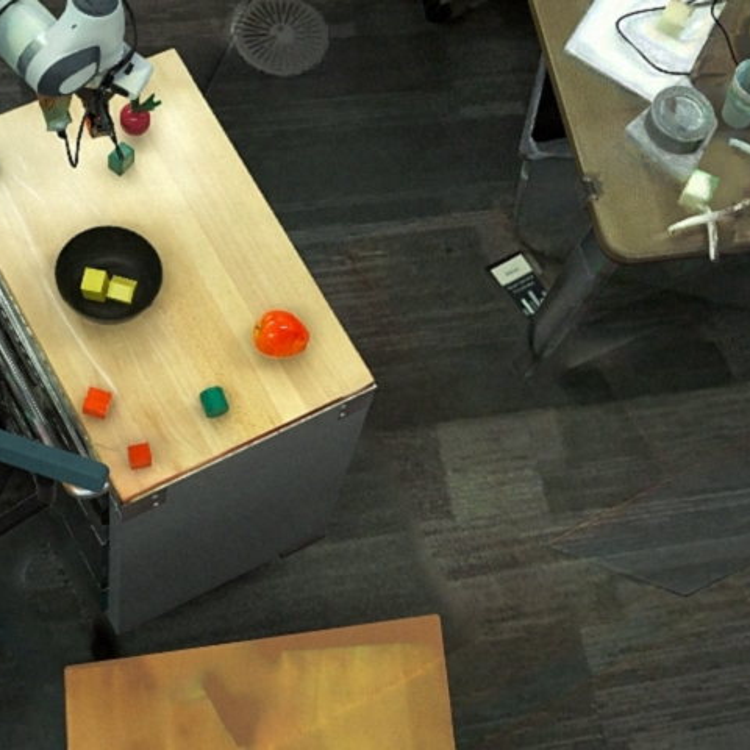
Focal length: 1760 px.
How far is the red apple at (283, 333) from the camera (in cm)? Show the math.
True span ~ 8.9 cm
Opposite edges: (253, 333), (308, 333)
Apparent span = 308 - 253 = 55 px
Depth = focal length * true span / apparent span = 1760 * 8.9 / 55 = 284.8 cm
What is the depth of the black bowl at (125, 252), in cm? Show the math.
True span ~ 16.4 cm
Opposite edges: (72, 237), (145, 310)
Apparent span = sqrt((145 - 72)**2 + (310 - 237)**2) = 103 px
Depth = focal length * true span / apparent span = 1760 * 16.4 / 103 = 280.2 cm
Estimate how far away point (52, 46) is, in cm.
252.7
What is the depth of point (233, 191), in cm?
294.8
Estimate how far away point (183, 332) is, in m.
2.83
